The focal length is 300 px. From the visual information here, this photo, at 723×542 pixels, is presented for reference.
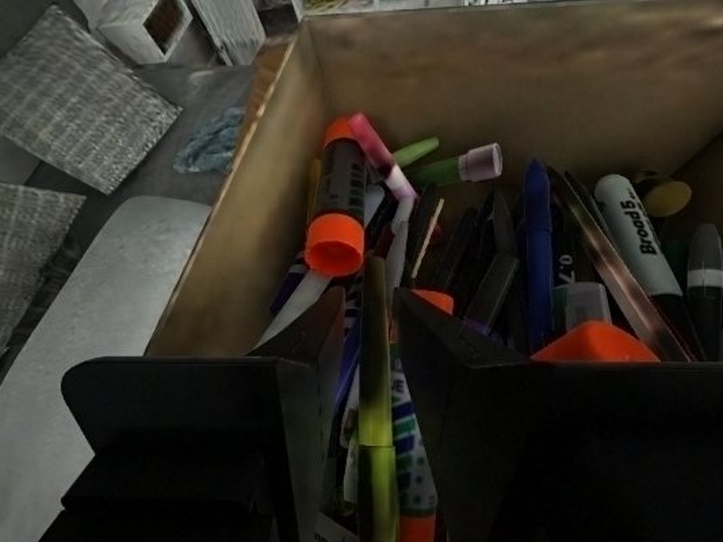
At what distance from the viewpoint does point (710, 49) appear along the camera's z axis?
133mm

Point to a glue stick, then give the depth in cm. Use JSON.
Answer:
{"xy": [328, 255], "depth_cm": 14.9}

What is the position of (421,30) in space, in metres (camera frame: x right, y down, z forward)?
(0.025, -0.108, 0.144)

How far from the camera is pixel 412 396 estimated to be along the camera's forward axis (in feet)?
0.289

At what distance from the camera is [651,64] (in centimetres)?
14.1

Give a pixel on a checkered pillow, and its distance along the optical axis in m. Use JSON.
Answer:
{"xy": [57, 88], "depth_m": 0.873}

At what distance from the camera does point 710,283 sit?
0.123 meters

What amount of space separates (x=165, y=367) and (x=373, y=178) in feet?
0.549

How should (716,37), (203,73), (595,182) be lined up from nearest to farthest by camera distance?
(716,37), (595,182), (203,73)

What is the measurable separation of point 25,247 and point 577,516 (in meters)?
1.120

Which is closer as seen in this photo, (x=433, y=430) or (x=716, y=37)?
(x=433, y=430)

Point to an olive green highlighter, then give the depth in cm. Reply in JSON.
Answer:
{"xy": [378, 365], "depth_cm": 12.1}

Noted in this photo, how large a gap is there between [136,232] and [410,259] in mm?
654

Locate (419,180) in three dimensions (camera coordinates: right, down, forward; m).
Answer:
(0.033, -0.054, 0.190)

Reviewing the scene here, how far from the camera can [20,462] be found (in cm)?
38.9

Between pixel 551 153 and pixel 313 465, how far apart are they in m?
0.205

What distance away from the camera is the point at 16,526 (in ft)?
1.168

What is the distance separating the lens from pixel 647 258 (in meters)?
0.139

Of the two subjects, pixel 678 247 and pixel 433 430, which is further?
pixel 678 247

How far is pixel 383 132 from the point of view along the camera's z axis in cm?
20.0
